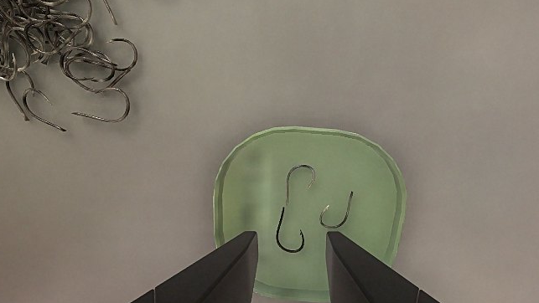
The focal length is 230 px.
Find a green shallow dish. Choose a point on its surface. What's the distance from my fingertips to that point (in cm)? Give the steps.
Where the fingertips would meet: at (291, 246), depth: about 7.6 cm
Green shallow dish: at (240, 205), depth: about 8.3 cm
Forward = object depth - fingertip depth = 8.3 - 7.6 = 0.7 cm
Right of the fingertips: about -1.9 cm
Down from the fingertips: about -1.3 cm
Straight-line distance = sqrt(forward^2 + right^2 + down^2) = sqrt(0.7^2 + (-1.9)^2 + (-1.3)^2) = 2.4 cm
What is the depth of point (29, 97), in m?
0.08
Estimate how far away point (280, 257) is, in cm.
8.8
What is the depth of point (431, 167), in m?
0.08
